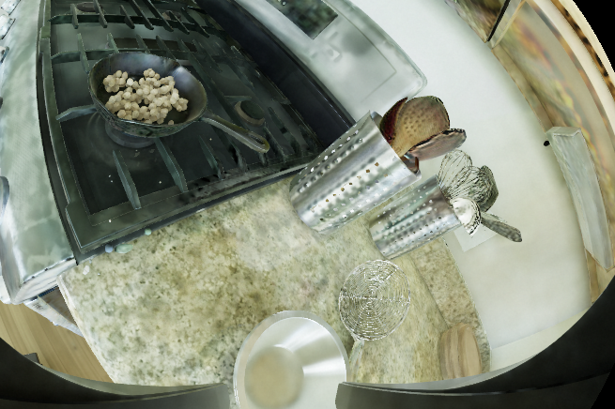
Query: The black stovetop at [173, 197]: how far in front of the fingers, along the direction the hand points? In millimeters, please. Answer in JSON.
Result: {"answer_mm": 183}
Query: From the fingertips, how would one move along the gripper's axes to arrive at the dish at [296, 398]? In millimeters, please. Answer in JSON. Use signs: + is left and up and forward.
Result: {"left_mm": -19, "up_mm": -159, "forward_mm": 134}
Query: pointing line of jaws within 30 millimetres of the silver utensil holder at [313, 202]
Answer in JSON.
Result: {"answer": false}
